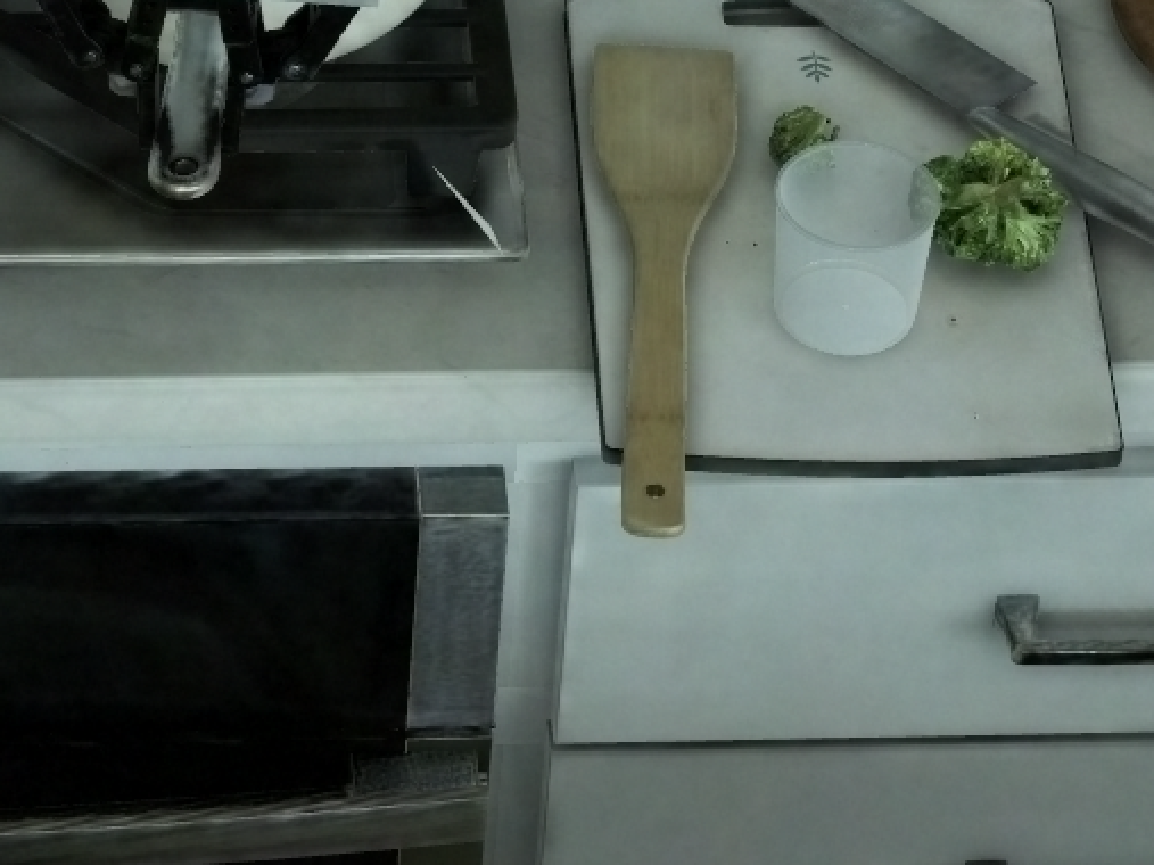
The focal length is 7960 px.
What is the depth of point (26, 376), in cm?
328.2
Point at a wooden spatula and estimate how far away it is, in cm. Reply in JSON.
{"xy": [658, 105], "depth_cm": 340.5}
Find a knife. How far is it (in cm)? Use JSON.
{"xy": [1075, 169], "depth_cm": 337.6}
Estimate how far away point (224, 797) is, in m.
3.430
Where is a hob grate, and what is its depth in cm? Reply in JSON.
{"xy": [488, 71], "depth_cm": 336.9}
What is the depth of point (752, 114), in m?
3.415
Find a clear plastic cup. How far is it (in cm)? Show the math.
Location: (841, 265)
Opposite edges: (856, 138), (856, 355)
Size in pixels = 355 - 138 = 217 px
Actual size ≈ 9.0 cm
Depth = focal length × actual size / size in pixels = 7960 × 9.0 / 217 = 330.1 cm
